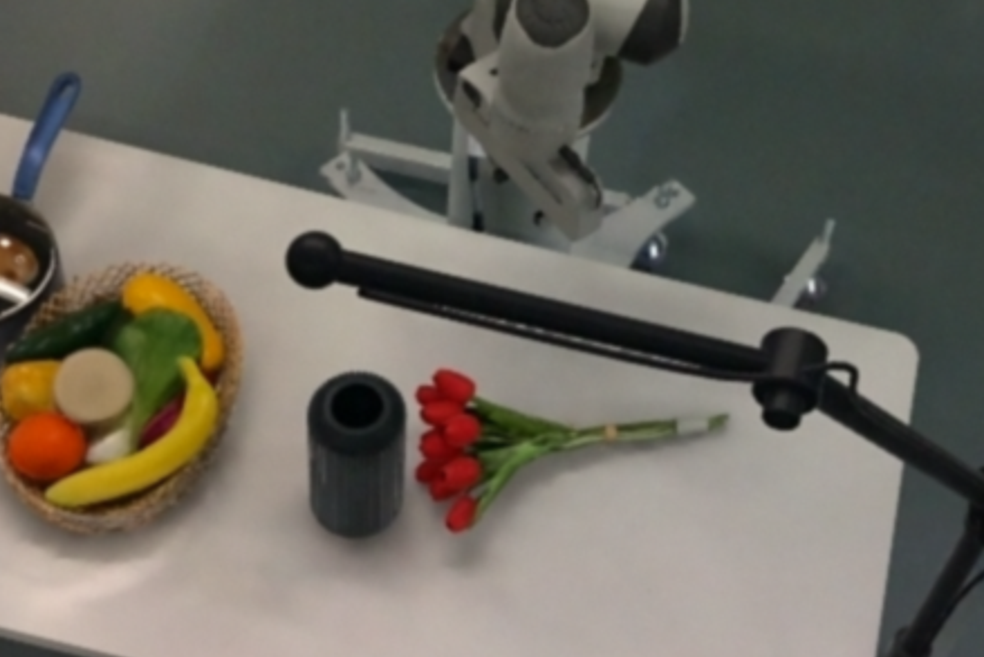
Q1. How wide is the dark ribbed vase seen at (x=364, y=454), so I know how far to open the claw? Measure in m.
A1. 0.10 meters.

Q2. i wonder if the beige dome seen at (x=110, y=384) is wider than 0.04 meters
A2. Yes.

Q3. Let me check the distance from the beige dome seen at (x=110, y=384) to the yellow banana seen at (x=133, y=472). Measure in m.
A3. 0.10 meters.

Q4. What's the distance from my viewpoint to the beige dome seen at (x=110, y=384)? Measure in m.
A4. 1.99 meters.

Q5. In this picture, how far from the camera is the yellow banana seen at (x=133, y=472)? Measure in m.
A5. 1.96 meters.

